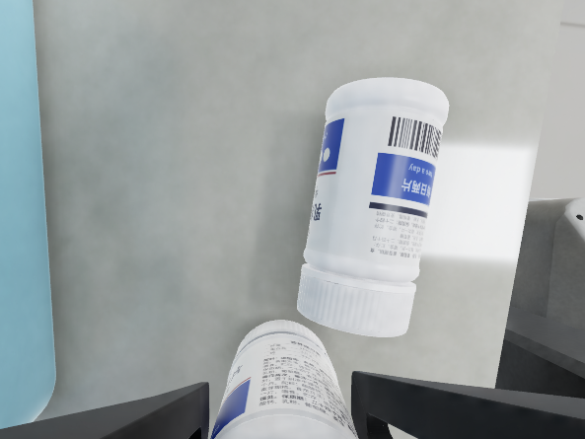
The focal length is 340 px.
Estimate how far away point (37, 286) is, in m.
0.15
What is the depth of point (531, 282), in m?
0.57
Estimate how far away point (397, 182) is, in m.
0.11
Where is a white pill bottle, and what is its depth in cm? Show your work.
Pixel: (403, 141)
Endpoints: (357, 289), (392, 78)
Size in the image = sqrt((392 - 357)^2 + (289 - 78)^2) = 214 px
Actual size ≈ 7.1 cm
Distance = focal length * actual size / size in the image = 340 * 7.1 / 214 = 11.3 cm
